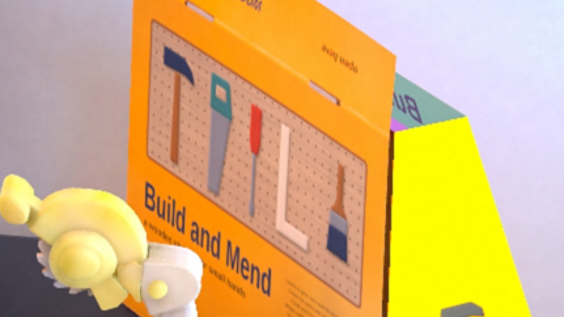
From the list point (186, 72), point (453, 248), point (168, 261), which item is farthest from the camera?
point (186, 72)

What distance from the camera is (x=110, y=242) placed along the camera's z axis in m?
2.145

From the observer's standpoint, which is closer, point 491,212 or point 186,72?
point 491,212

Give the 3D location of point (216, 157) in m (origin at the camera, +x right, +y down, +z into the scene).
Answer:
(-0.053, -0.001, 2.457)

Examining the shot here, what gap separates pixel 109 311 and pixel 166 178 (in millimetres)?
153

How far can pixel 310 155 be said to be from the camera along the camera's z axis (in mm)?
2330

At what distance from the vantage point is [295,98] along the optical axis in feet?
7.667

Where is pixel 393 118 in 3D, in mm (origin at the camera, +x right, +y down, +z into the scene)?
(88, -32, 2395)

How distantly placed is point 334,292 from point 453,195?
12.7 centimetres

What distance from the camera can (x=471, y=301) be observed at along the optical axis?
232.9cm

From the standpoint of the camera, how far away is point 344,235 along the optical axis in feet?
7.560

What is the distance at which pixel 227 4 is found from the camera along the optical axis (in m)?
2.415

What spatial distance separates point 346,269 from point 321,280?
4.2 centimetres

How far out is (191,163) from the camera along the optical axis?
249.2 cm

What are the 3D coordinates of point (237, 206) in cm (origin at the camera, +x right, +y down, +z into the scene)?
(-3.6, 3.8, 244.1)

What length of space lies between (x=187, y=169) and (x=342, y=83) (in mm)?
263

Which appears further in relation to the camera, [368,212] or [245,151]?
[245,151]

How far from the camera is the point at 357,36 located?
7.411 feet

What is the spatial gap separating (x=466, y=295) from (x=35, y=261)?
20.54 inches

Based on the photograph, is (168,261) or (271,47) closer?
(168,261)

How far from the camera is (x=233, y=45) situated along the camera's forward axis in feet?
7.892

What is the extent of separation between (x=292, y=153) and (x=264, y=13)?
0.113 meters

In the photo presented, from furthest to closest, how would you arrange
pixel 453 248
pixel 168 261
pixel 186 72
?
pixel 186 72 > pixel 453 248 > pixel 168 261
